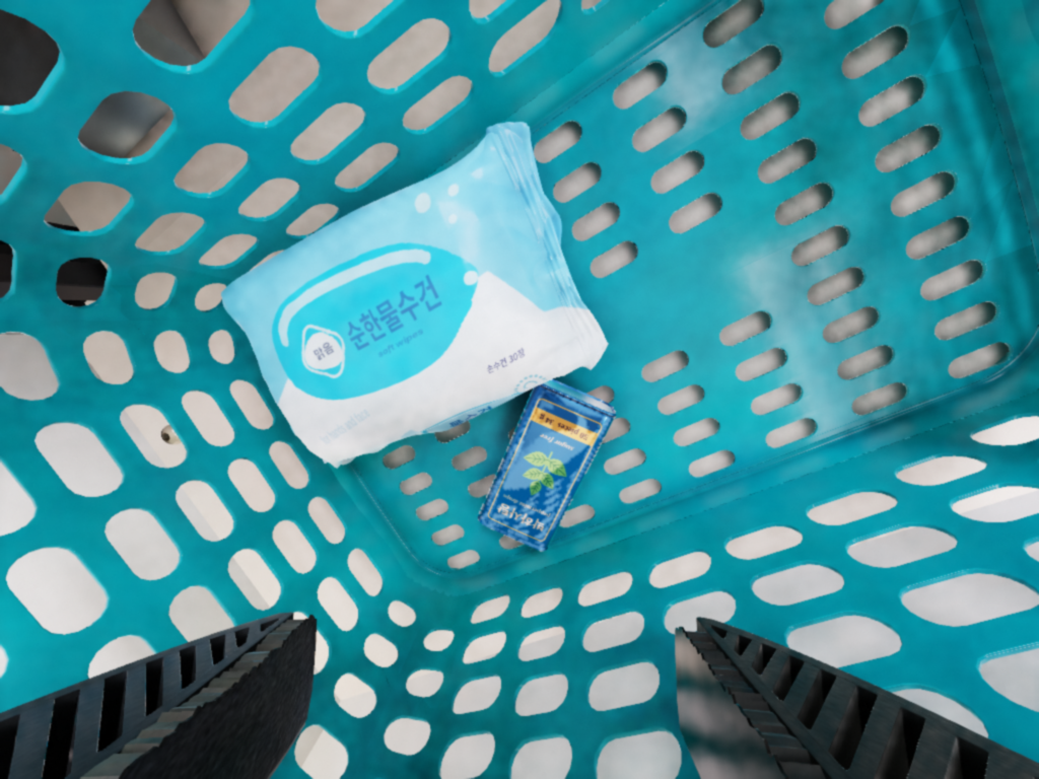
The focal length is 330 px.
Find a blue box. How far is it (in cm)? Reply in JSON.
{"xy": [568, 435], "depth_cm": 14.4}
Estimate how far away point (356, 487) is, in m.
0.188
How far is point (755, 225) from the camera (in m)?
0.135
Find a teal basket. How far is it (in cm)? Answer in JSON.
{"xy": [707, 276], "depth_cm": 14.2}
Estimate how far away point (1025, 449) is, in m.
0.111
